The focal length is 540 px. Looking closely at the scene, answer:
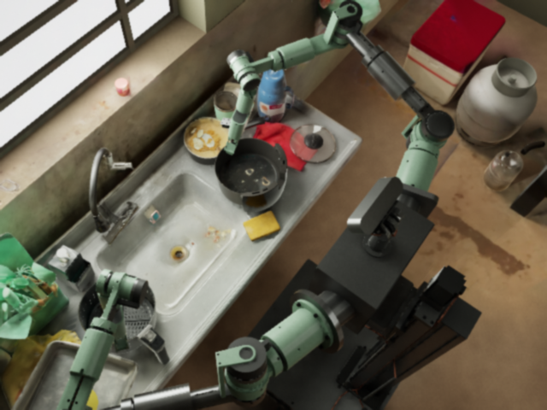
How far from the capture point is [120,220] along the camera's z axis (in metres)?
1.81

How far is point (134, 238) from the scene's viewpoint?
1.89 m

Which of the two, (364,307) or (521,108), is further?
(521,108)

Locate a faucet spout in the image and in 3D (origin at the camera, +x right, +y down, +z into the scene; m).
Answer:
(99, 224), at (-0.521, 0.058, 1.622)

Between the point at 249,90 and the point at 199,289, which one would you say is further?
the point at 199,289

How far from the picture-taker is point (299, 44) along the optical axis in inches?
59.34

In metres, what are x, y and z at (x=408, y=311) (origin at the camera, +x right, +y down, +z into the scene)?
(0.344, 0.272, 1.383)

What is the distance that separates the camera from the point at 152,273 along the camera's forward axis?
1.87 meters

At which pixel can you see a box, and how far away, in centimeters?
(468, 30), 305.6 centimeters

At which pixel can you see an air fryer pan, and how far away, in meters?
[259,179], 1.929 meters

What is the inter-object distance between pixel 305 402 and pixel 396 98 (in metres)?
1.20

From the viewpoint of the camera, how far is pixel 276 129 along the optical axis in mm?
2017

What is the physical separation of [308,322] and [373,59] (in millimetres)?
734

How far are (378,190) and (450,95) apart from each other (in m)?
2.23

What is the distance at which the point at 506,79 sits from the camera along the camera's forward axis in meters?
2.81

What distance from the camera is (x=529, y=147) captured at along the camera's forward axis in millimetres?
2727

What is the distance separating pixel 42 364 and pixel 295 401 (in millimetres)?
958

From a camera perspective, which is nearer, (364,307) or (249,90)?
(364,307)

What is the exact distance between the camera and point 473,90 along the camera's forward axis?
9.376ft

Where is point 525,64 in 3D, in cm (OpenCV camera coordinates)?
(130.2, -72.7, 280.2)

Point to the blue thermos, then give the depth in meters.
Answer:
(270,108), 1.964 meters

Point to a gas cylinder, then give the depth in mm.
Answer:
[492, 97], 2790 mm
